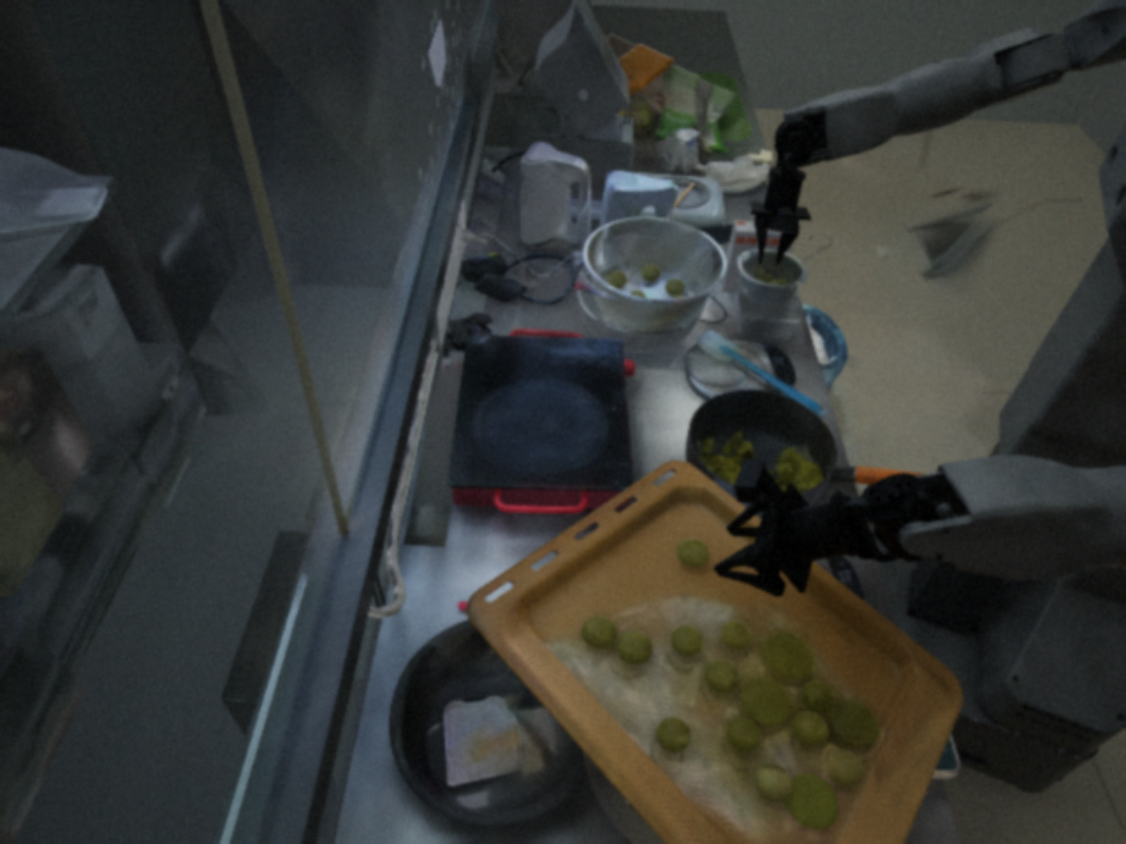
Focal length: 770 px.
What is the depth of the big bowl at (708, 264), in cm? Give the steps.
Real span ~ 23.9 cm
Opposite edges: (582, 251), (710, 293)
Span in the image = sqrt((710 - 582)**2 + (293 - 251)**2) = 135 px
Depth = focal length * real span / span in the image = 770 * 23.9 / 135 = 136.3 cm
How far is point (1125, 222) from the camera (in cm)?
98.0
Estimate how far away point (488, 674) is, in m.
0.987
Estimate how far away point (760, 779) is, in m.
0.751
